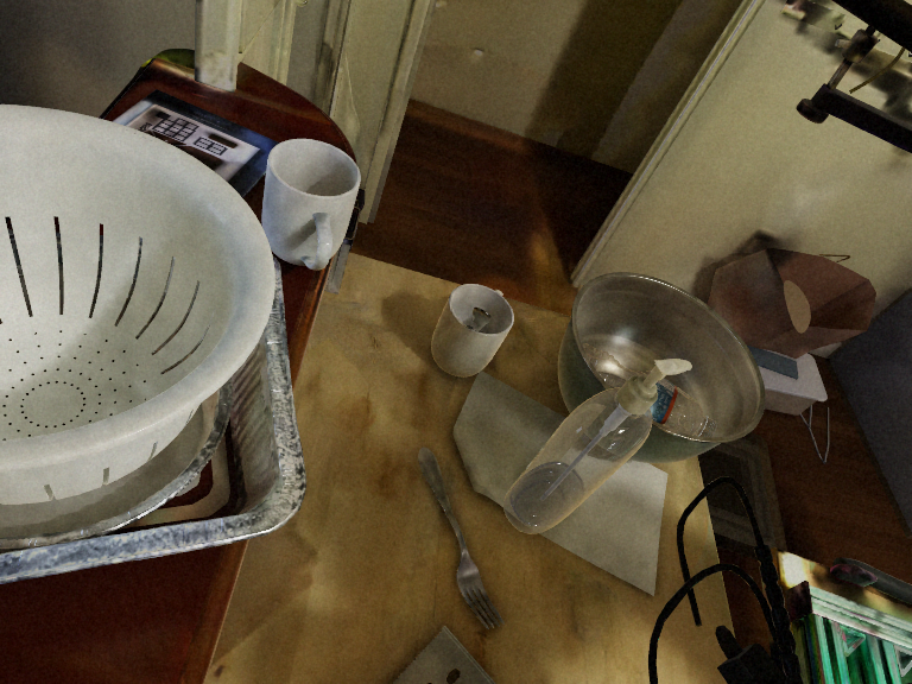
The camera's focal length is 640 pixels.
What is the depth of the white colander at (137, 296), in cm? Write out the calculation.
Physical span ≈ 22.5 cm
Endpoints: (137, 130), (137, 469)
Apparent span = 469 - 130 = 339 px
Depth = focal length × physical span / apparent span = 640 × 22.5 / 339 = 42.5 cm
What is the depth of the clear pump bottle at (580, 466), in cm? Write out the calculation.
Physical span ≈ 6.8 cm
Endpoints: (551, 437), (599, 485)
Apparent span = √((599 - 551)² + (485 - 437)²) = 68 px
Depth = focal length × physical span / apparent span = 640 × 6.8 / 68 = 64.0 cm
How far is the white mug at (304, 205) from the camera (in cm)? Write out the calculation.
Physical span ≈ 11.8 cm
Endpoints: (290, 263), (321, 141)
Apparent span = √((321 - 290)² + (263 - 141)²) = 126 px
Depth = focal length × physical span / apparent span = 640 × 11.8 / 126 = 59.9 cm
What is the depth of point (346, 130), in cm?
209.2
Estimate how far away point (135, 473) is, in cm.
44.8
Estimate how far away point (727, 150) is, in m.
2.061
